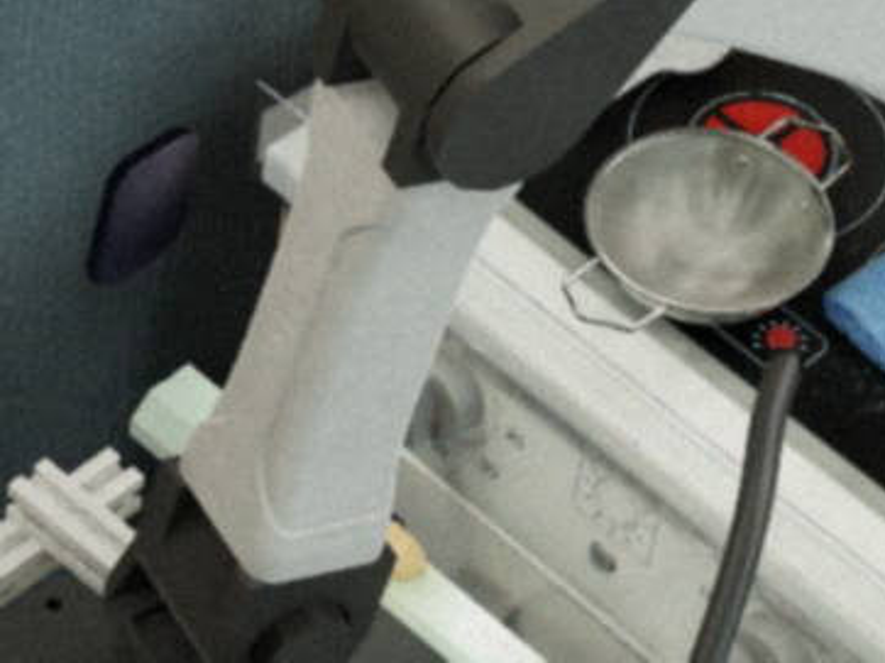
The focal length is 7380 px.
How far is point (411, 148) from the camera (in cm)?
244.1
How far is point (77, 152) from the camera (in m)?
2.995
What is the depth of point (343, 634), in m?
2.608
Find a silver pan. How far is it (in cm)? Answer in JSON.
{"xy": [759, 233], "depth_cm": 293.4}
